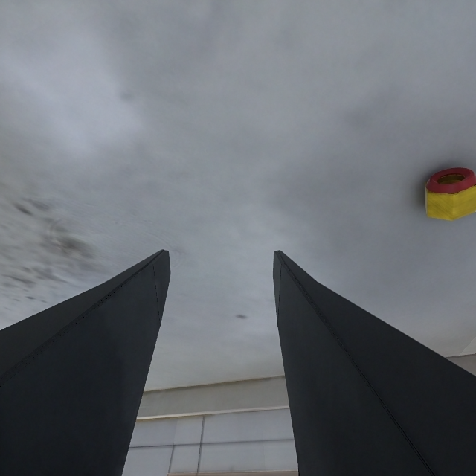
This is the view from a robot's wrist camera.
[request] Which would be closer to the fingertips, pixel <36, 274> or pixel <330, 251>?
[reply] I'd say pixel <330, 251>.
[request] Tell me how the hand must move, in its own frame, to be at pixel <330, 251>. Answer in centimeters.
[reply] The gripper should go 9.0cm right, 1.8cm down and 8.7cm forward.
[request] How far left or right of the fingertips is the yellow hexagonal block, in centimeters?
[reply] Roughly 13.3cm right for the yellow hexagonal block.
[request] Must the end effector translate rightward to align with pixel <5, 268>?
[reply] no
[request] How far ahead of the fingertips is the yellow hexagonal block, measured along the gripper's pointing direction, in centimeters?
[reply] 4.8cm along the approach axis.
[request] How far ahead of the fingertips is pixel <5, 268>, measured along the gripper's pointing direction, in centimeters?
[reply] Around 9.3cm to go.
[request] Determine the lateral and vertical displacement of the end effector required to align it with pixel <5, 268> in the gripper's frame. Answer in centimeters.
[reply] The gripper should go 21.7cm left and 3.8cm down.
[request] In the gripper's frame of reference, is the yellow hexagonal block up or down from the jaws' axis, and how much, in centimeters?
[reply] Target offset 3.8cm up.
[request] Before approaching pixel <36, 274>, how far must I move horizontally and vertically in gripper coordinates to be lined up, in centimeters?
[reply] Shift 19.2cm left and 4.5cm down.
